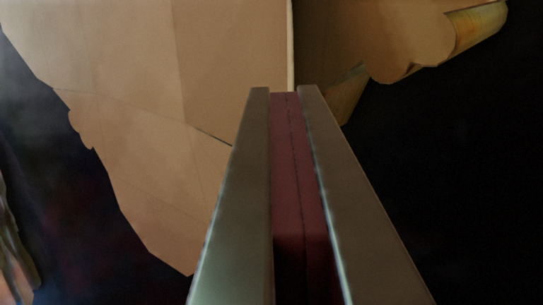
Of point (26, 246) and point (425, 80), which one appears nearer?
point (425, 80)

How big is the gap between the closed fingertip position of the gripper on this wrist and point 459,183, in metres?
0.148

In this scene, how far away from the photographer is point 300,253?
37 millimetres

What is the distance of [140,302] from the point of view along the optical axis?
0.461m

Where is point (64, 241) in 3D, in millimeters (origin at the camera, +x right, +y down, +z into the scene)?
(-264, 114, 536)

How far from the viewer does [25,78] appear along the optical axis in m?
0.441

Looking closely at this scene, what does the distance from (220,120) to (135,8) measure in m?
0.081

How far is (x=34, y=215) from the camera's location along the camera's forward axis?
571 millimetres

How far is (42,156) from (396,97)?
0.430 m

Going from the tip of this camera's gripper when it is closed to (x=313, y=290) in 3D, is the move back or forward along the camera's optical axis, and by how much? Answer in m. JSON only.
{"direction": "back", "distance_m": 0.042}

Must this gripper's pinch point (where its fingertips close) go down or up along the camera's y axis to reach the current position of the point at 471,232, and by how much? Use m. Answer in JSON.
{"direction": "down", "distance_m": 0.040}

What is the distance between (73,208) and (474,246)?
0.430 m

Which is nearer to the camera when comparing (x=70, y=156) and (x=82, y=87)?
(x=82, y=87)

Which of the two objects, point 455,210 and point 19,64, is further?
point 19,64

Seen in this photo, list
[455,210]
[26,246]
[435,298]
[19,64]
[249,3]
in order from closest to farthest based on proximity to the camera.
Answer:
[249,3] < [455,210] < [435,298] < [19,64] < [26,246]

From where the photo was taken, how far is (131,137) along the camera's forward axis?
0.946 feet

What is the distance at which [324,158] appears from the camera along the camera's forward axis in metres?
0.049

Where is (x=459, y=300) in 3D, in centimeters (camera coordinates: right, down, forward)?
(9.9, 7.8, 22.0)

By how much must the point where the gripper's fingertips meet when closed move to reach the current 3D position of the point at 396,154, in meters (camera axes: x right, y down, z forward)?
(0.061, 0.002, 0.133)

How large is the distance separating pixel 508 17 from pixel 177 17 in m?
0.149

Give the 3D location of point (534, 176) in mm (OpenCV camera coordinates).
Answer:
(111, 10, 178)

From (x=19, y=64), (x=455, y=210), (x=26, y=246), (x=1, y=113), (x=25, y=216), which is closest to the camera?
(x=455, y=210)

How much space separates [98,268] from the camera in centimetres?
49.9

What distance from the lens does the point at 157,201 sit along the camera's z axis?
30.0 centimetres

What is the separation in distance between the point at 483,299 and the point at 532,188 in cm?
6.7

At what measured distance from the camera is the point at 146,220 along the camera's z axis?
0.324m
